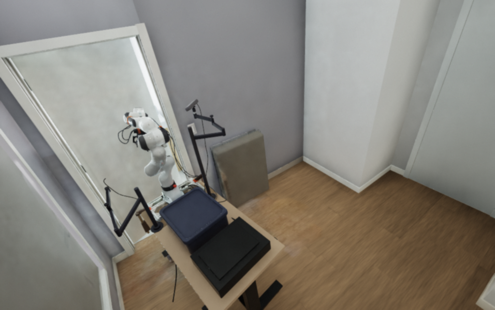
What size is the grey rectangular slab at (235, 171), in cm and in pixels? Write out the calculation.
Physical span ≈ 62.6 cm
Edge pixels: (218, 176), (266, 163)
Span in the image = √((266 − 218)² + (176 − 163)²) = 50 px
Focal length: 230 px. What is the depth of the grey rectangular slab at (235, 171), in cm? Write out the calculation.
Depth = focal length × physical span ÷ span in the image = 230 × 62.6 ÷ 50 = 288.0 cm
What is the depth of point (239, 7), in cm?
207.3
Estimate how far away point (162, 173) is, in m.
1.95
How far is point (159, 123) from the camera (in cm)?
242.0
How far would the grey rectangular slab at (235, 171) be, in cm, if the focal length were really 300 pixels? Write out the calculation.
Depth = focal length × physical span ÷ span in the image = 300 × 62.6 ÷ 50 = 375.6 cm
